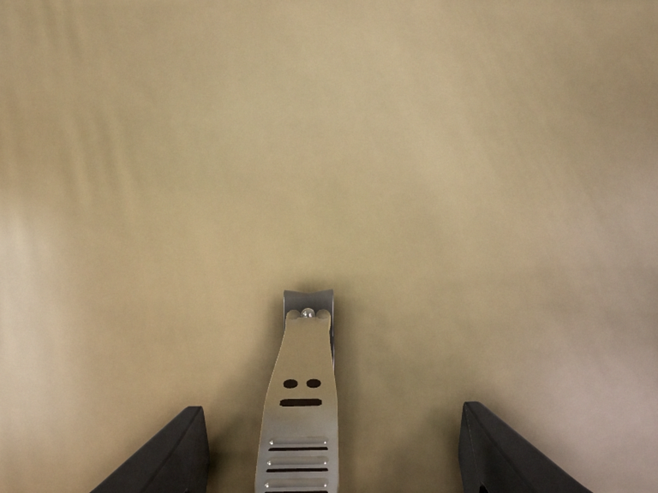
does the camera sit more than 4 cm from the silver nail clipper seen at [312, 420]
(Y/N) Y.
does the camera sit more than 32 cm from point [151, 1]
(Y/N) N.
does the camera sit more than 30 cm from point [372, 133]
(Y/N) N.
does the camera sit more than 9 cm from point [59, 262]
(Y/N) Y.
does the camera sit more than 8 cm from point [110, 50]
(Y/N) Y.
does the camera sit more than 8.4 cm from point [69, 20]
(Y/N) Y.
